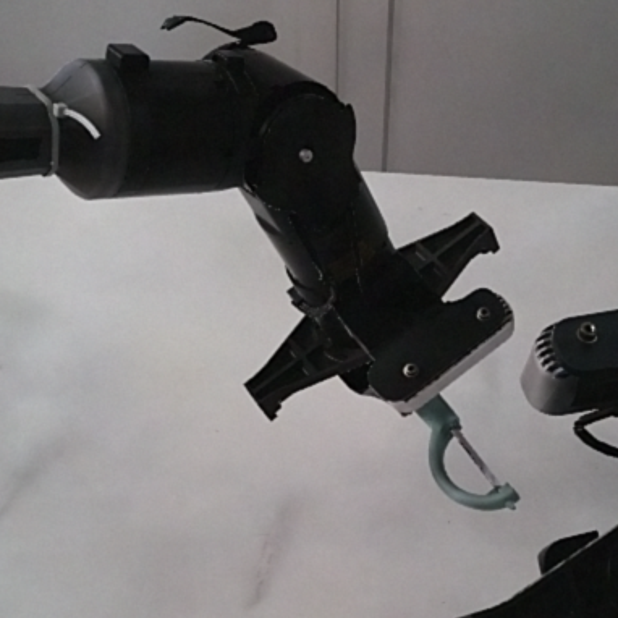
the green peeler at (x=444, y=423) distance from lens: 62.1 cm
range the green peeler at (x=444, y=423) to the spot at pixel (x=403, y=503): 7.5 cm
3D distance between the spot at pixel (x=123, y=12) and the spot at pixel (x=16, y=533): 94.9 cm
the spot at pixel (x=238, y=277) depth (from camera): 88.1 cm
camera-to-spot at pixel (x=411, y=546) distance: 63.6 cm
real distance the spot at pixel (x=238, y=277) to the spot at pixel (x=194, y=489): 24.9 cm
